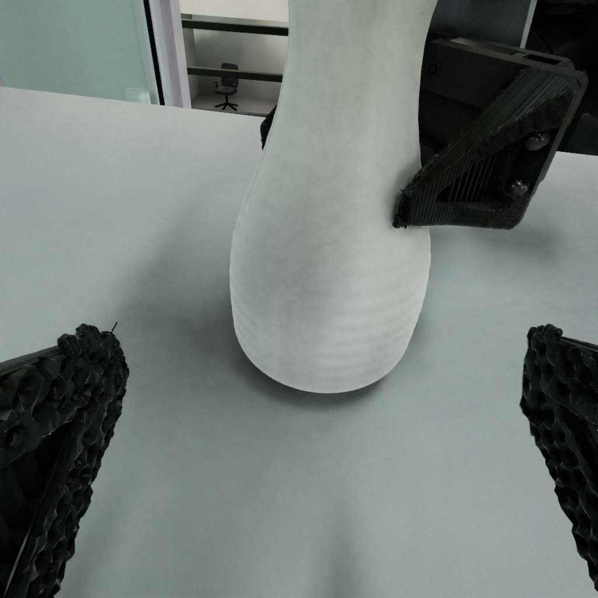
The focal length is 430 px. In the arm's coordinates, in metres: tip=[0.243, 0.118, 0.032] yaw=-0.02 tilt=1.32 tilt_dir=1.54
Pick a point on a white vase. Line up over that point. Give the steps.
White vase: at (291, 271)
Going straight down, the gripper lands at: (295, 541)
Gap right in the picture: about -0.006 m
Gap up in the picture: about 0.071 m
Picture right, in the arm's axes = (cos(yaw), sin(yaw)) = (cos(-0.02), sin(-0.02)) = (1.000, -0.020)
Picture up, in the arm's axes = (-sin(yaw), cos(yaw)) = (0.020, 1.000)
Move = gap right * picture right + gap up * picture up = -0.006 * (1.000, -0.020) + 0.071 * (0.020, 1.000) = (-0.005, 0.071) m
New position = tip + move = (0.243, 0.118) + (-0.005, 0.071) = (0.238, 0.189) m
Distance to move = sqrt((-0.005)^2 + 0.071^2) = 0.071 m
Already lined up (within 0.02 m)? 0.071 >= 0.02, so no
